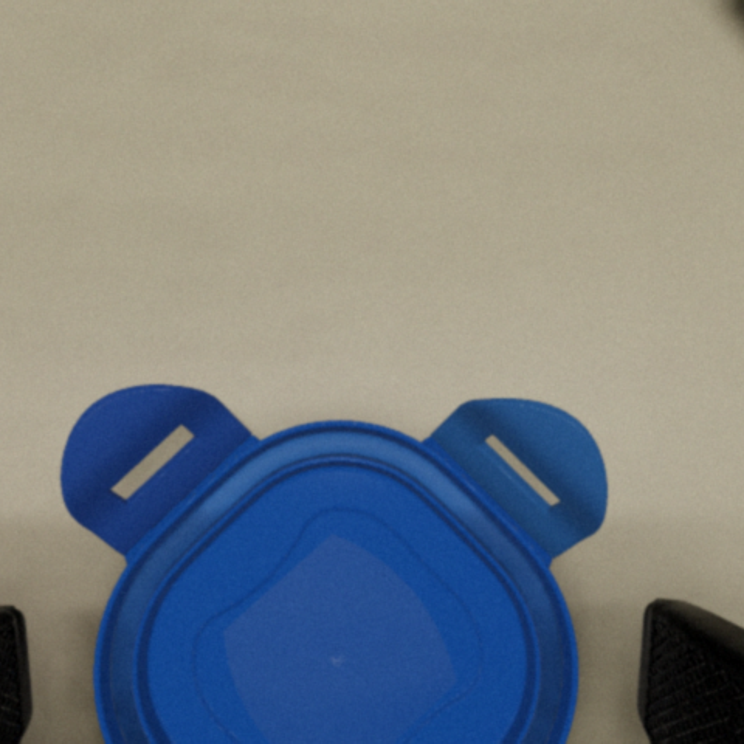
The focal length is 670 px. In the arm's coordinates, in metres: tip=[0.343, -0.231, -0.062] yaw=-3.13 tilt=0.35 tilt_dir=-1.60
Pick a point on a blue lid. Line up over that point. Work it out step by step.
Blue lid: pixel (468, 645)
Going straight down, the gripper lands at: (336, 635)
Offset right in the image ~ 0.025 m
Offset up in the image ~ -0.002 m
Image right, in the arm's axes = (cos(yaw), sin(yaw)) = (cos(-3.13), sin(-3.13)) = (-1.000, -0.012)
Image up, in the arm's axes = (-sin(yaw), cos(yaw)) = (0.012, -1.000)
Move = offset right * image right + offset up * image up = 0.025 * (-1.000, -0.012) + (-0.002) * (0.012, -1.000) = (-0.025, 0.002) m
Goal = tip + move = (0.343, -0.231) + (-0.025, 0.002) = (0.318, -0.229) m
Distance to move = sqrt((-0.025)**2 + 0.002**2) = 0.025 m
Lined up already (within 0.02 m)? 0.025 >= 0.02, so no
